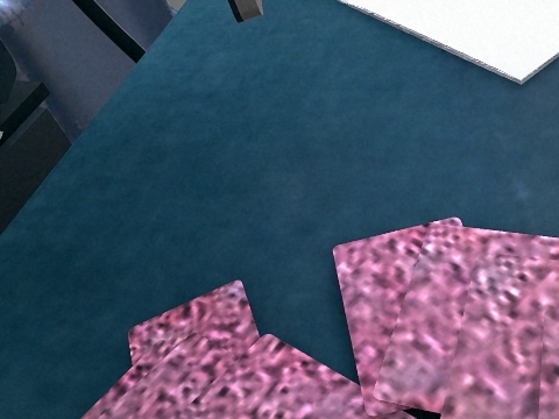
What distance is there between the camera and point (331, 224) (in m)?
0.358

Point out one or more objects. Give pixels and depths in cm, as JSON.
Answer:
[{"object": "playing card", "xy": [494, 327], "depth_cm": 28.1}]

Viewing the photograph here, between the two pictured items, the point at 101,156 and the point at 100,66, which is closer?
the point at 101,156

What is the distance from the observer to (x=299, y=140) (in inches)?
16.13

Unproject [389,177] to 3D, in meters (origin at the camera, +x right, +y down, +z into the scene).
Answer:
(0.053, -0.015, 0.366)

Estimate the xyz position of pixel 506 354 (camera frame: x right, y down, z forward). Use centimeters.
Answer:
(8.1, 5.2, 27.2)

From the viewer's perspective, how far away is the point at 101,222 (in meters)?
0.418

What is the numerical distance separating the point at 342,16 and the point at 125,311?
23.7 cm

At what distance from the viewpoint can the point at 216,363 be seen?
31.6 centimetres

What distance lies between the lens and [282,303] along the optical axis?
33.4 centimetres

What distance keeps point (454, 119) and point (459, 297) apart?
0.380ft

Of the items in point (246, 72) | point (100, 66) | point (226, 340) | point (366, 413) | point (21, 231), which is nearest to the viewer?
point (366, 413)

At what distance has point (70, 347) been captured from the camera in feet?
1.179

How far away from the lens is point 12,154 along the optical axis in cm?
51.5

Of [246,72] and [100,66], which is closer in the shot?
[246,72]

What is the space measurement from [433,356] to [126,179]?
22.5 cm

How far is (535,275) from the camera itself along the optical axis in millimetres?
293

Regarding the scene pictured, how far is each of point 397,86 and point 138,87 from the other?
0.184 metres
